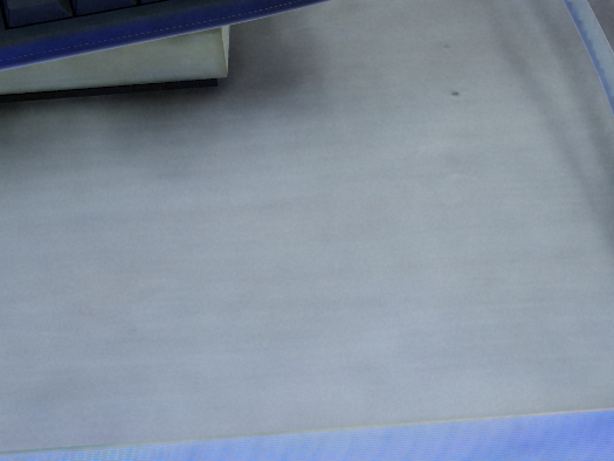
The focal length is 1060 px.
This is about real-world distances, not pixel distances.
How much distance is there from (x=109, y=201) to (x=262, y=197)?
52 mm

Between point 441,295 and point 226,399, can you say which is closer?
point 226,399

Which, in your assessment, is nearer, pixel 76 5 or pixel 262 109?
pixel 76 5

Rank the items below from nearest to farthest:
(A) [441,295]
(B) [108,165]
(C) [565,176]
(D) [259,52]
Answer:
(A) [441,295]
(C) [565,176]
(B) [108,165]
(D) [259,52]

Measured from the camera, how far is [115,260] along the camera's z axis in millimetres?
339

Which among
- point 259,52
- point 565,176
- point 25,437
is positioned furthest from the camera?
point 259,52

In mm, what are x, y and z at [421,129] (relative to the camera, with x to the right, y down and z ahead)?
(41, -36, 380)

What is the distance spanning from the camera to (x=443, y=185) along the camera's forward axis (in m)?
0.355

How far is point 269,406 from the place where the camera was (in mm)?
289

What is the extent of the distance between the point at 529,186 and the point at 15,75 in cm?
19.5

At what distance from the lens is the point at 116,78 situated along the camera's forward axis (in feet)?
1.327

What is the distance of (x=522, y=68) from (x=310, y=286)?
0.139m

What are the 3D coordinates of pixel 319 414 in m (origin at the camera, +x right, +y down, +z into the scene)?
(0.003, 0.050, 0.286)

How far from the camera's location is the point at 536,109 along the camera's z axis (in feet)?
1.261

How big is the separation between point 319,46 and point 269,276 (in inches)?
5.28

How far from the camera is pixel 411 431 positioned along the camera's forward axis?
0.283 meters

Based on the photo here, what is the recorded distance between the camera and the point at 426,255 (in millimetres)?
330

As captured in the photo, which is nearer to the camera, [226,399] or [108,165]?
[226,399]

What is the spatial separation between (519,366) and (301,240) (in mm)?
84

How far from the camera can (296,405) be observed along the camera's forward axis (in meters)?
0.289

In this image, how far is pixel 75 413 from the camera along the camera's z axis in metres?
0.293

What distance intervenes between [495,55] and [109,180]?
0.157 m

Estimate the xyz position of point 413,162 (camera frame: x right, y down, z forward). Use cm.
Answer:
(3.7, -2.4, 36.6)
